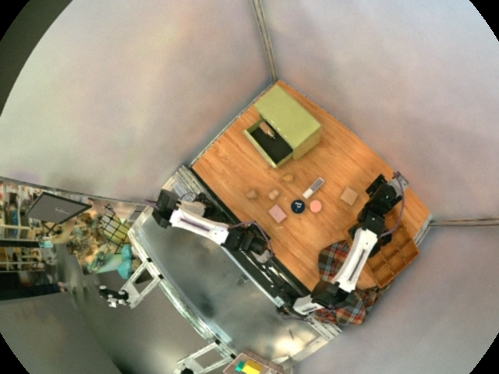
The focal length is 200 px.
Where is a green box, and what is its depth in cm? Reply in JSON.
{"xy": [305, 134], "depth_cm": 74.2}
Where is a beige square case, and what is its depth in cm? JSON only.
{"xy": [348, 195], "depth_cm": 83.3}
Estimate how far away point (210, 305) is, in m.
0.903
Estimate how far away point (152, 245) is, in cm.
103.5
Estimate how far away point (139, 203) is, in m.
1.022
